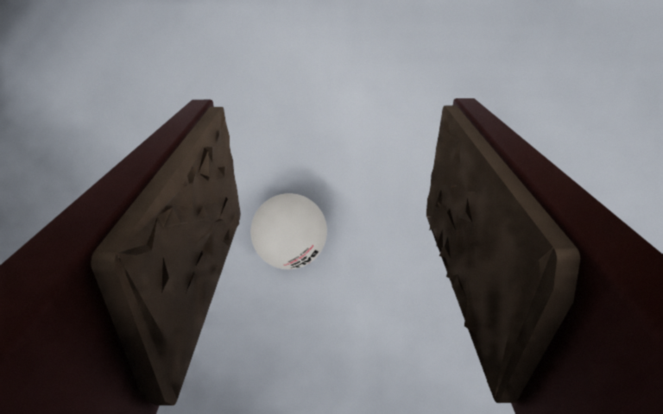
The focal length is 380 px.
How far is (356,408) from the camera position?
26.8 centimetres

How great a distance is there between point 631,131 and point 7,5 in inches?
12.90

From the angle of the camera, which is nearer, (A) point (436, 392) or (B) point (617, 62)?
(B) point (617, 62)

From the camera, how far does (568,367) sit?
0.110 feet

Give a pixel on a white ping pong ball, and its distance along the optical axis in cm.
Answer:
(298, 234), 18.4 cm

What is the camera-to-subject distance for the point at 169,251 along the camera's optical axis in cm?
4.1

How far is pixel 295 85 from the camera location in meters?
0.201

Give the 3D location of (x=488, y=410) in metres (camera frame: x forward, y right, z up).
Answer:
(0.269, 0.110, -0.143)

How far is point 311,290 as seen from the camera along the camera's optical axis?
239 millimetres

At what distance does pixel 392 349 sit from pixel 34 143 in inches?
9.58

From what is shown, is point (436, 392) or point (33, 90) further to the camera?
point (436, 392)

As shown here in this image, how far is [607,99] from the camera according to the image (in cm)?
20.3

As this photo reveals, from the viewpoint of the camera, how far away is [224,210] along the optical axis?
6.2cm

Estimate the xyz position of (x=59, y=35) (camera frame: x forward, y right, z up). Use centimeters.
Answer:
(19.3, -13.6, 8.6)

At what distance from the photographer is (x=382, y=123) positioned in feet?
0.679

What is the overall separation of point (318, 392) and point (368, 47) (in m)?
0.221

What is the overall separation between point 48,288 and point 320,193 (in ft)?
0.632

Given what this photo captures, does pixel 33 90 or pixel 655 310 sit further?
pixel 33 90
